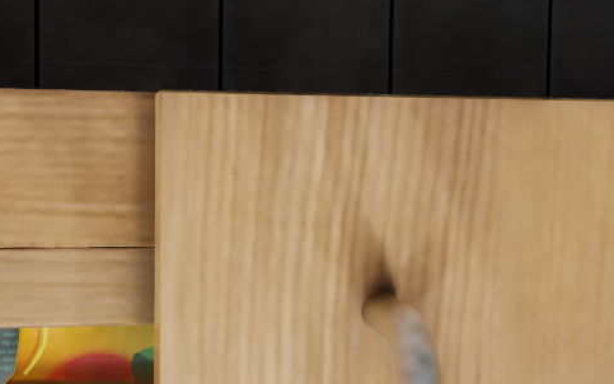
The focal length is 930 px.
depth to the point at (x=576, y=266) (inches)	9
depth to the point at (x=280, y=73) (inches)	20
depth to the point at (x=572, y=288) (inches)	9
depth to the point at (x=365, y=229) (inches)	9
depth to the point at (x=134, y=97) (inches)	9
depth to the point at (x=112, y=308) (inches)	9
